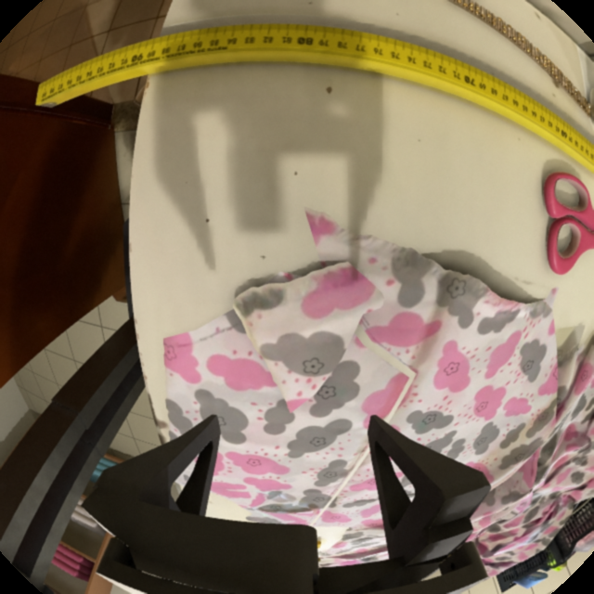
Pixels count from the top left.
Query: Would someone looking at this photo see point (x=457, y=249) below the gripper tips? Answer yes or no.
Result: no
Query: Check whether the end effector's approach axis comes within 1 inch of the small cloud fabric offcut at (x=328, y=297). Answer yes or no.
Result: no
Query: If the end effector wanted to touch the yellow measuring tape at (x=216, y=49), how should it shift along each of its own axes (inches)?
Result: left: 1.7, up: 8.1, forward: 1.0
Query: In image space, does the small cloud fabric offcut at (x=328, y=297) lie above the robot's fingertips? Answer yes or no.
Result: yes
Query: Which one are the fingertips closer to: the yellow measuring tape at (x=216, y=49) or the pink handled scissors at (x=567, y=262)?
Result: yellow measuring tape
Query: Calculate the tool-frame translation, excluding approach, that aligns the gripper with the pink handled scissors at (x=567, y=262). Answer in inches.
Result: right: 9.4, up: 3.6
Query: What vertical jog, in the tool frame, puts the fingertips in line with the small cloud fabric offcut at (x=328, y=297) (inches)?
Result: up: 2.2
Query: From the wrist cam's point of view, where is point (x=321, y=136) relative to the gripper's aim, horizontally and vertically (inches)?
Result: right: 0.6, up: 6.1
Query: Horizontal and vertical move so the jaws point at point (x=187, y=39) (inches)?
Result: left: 2.4, up: 8.6
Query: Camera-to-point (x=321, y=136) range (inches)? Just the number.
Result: 5.4
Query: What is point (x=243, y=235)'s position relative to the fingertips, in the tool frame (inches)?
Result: left: 1.2, up: 3.7, forward: 2.2
